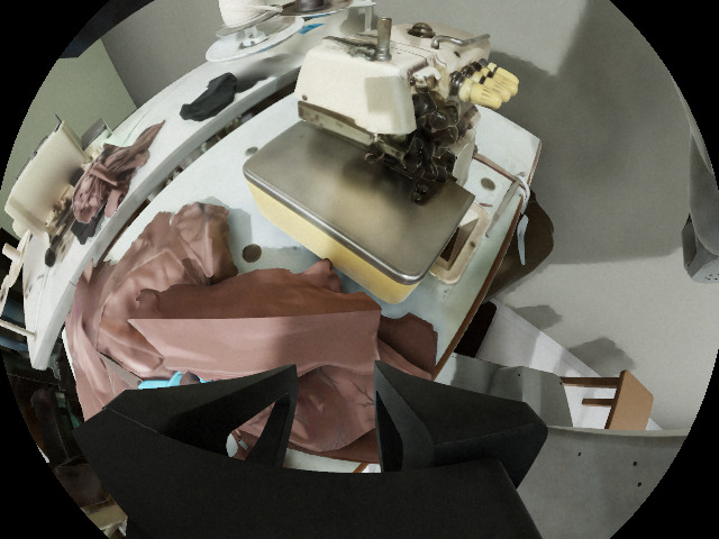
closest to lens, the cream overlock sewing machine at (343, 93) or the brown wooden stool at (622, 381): The cream overlock sewing machine.
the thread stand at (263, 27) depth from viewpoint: 19.3 cm.
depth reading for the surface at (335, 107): 17.7 cm.
